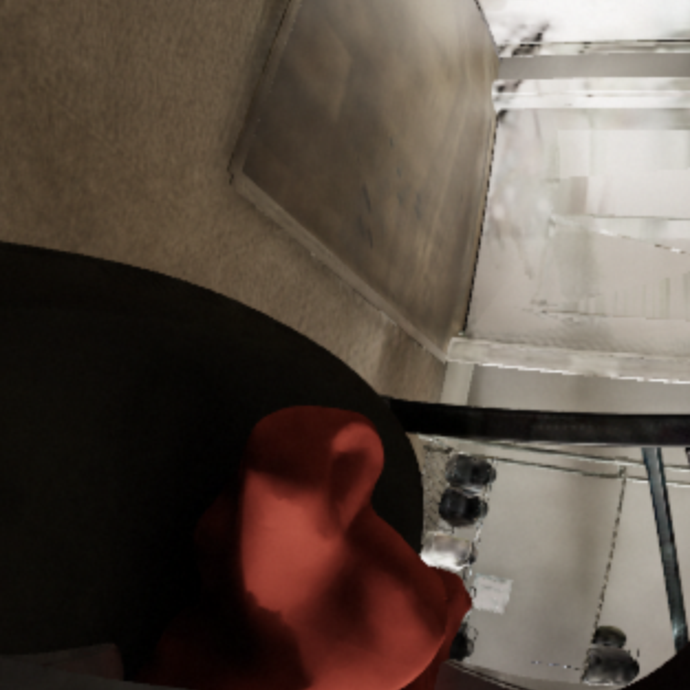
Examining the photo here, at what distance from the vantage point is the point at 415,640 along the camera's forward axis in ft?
0.672

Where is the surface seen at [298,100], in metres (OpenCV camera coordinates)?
(-0.081, -0.432, 1.124)

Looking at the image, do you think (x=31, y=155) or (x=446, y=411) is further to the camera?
(x=31, y=155)

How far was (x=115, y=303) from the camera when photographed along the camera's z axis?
0.647ft

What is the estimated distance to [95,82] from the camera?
714 mm

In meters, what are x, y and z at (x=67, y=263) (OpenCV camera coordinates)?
(-0.082, -0.022, 0.184)

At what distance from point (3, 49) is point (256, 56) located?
1.615 feet

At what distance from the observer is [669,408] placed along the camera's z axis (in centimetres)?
179.0

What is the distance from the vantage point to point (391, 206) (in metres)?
1.544

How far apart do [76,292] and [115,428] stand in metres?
0.045

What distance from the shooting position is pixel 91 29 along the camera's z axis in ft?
2.262

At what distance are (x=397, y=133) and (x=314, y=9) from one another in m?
0.463

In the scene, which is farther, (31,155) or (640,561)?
(640,561)

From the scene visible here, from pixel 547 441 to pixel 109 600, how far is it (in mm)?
356

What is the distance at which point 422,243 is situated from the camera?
5.763 ft

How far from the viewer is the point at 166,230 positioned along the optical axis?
874mm

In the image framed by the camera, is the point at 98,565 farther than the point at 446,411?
No

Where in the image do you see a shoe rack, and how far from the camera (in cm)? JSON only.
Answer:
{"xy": [627, 461], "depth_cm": 134.7}
